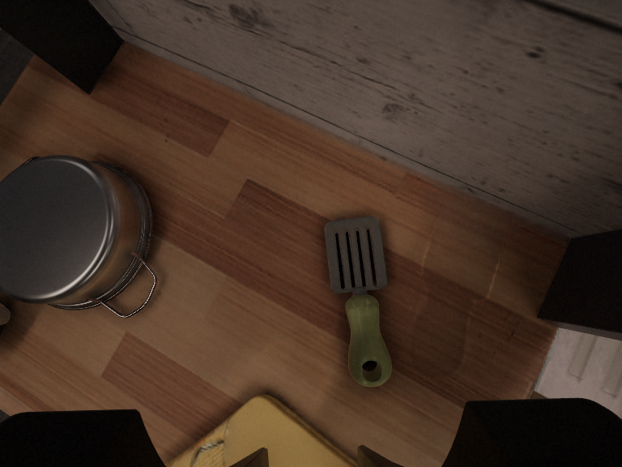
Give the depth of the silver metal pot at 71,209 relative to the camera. Along the camera's viewing axis, the silver metal pot at 71,209 is 17 centimetres out.
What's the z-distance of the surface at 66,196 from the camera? From where the picture was taken, the surface at 66,196 is about 18 centimetres away.
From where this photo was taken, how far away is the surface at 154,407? The estimated depth of the surface at 154,407 from the camera is 18 centimetres.
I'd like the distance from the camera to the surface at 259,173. The surface at 259,173 lies at roughly 20 centimetres from the camera.
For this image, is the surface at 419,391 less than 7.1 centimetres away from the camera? no
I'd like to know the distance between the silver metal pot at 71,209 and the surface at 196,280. The distance from the silver metal pot at 71,209 to the surface at 196,280 is 8 centimetres.
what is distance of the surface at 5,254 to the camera The surface at 5,254 has a depth from the camera of 17 centimetres.
